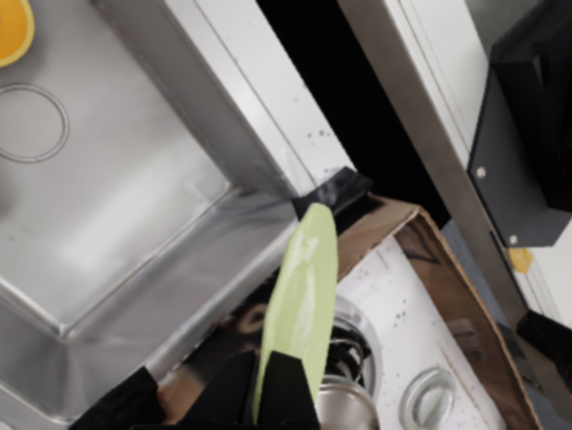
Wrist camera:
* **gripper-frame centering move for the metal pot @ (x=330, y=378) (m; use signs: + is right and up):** (0.025, -0.041)
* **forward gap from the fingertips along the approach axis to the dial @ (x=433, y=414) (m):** 0.167
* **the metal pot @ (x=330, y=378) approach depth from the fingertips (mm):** 82
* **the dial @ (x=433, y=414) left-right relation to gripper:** right
